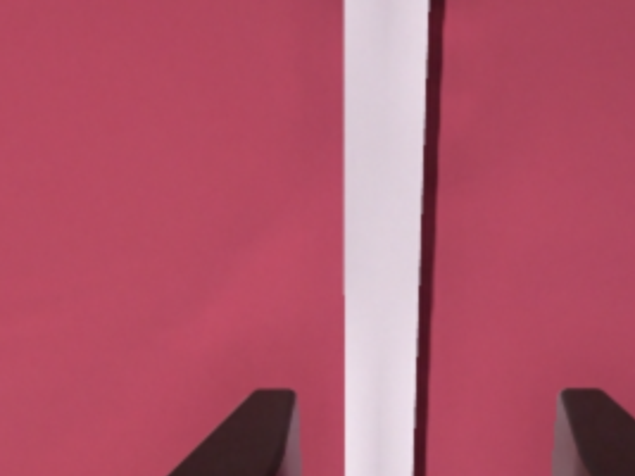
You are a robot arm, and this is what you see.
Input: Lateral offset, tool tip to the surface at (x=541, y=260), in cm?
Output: 1.2 cm right.
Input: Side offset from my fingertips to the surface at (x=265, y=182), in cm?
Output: 1.6 cm left.
